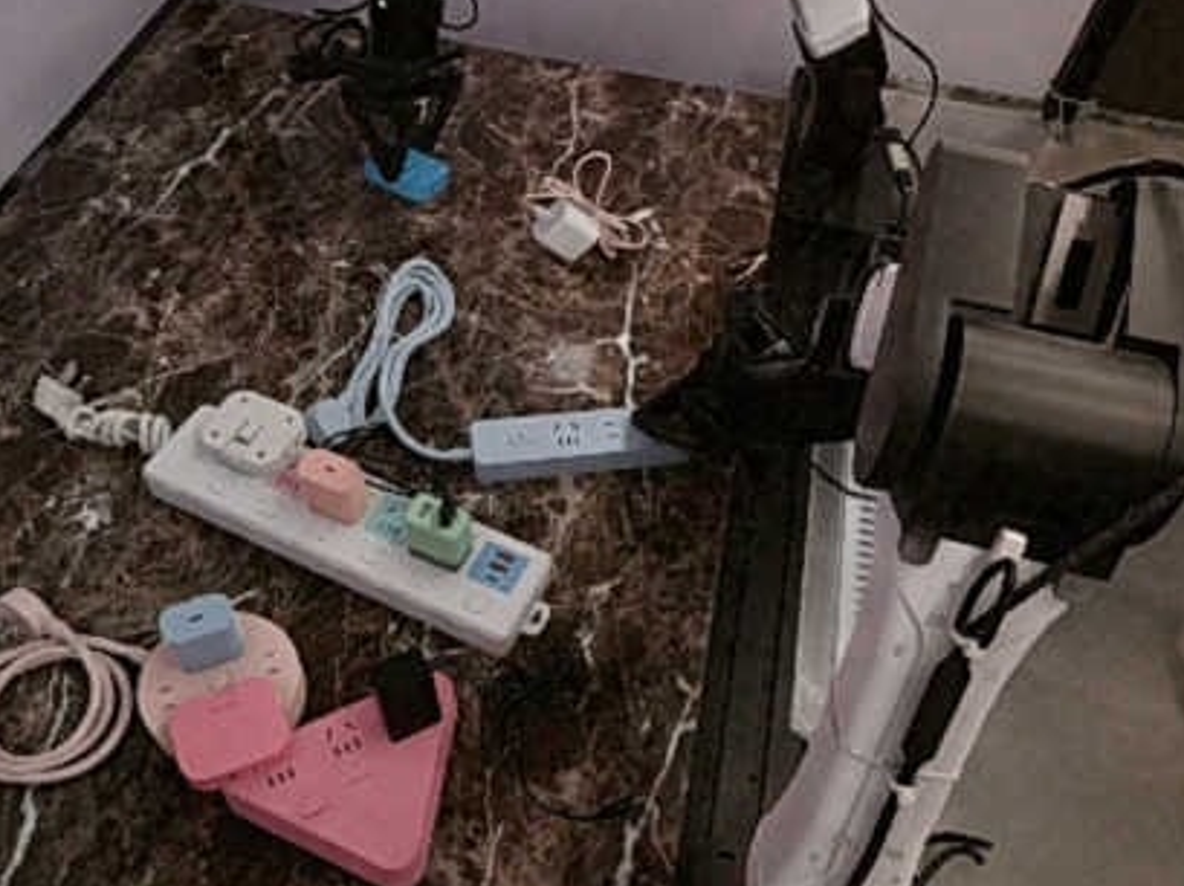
Q: is the orange pink plug at 322,487 over 8cm wide
(A) No
(B) Yes
A: A
Q: Calculate the distance from the pink triangular socket at 331,800 to the orange pink plug at 322,487.
(A) 9.9cm
(B) 20.9cm
(C) 4.6cm
A: B
Q: How far into the scene is the orange pink plug at 322,487, counting from the camera?
(A) 267.0cm
(B) 131.8cm
(C) 32.2cm
(D) 65.1cm
A: D
